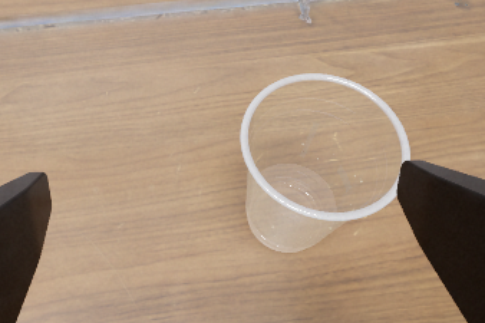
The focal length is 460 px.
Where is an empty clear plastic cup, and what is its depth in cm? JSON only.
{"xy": [312, 174], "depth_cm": 36.2}
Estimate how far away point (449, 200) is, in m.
0.09
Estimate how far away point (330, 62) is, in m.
0.45
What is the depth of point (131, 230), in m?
0.36
